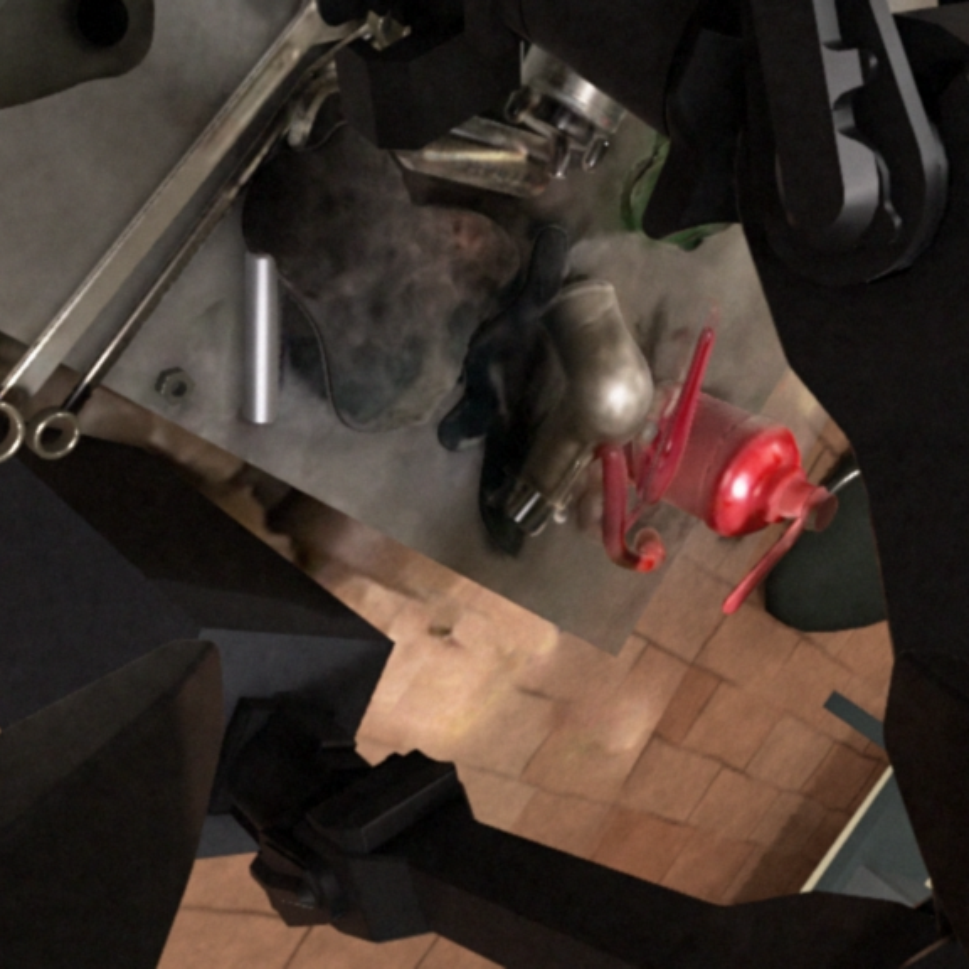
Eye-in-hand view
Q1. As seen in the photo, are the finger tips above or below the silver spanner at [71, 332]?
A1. below

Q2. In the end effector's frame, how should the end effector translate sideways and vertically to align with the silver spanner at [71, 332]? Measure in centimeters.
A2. 16.8 cm left / 3.4 cm down

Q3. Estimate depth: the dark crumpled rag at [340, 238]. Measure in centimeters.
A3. 48.5 cm

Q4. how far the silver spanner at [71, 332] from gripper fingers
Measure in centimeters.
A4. 37.7 cm

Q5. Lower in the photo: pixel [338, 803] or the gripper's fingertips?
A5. pixel [338, 803]

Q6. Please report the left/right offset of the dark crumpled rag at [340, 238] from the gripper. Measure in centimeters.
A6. 6.8 cm left

